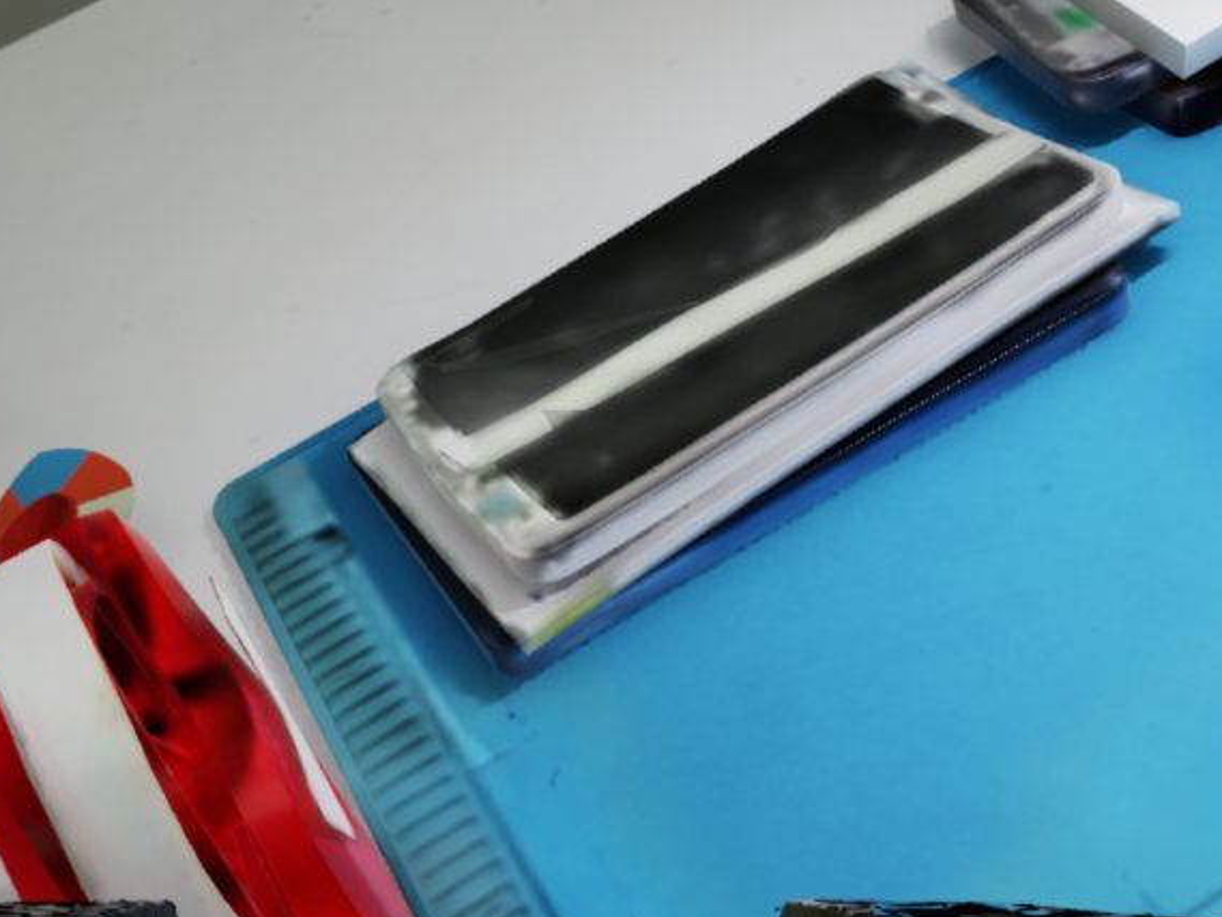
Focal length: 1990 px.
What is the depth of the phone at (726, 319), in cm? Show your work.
Real size ≈ 15.7 cm
Endpoints: (442, 494), (1030, 133)
Size in pixels = √((1030 − 442)² + (494 − 133)²) = 690 px
Depth = focal length × real size ÷ size in pixels = 1990 × 15.7 ÷ 690 = 45.3 cm
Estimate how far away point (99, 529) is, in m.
0.354
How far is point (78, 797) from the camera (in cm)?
29.1
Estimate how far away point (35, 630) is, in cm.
30.5
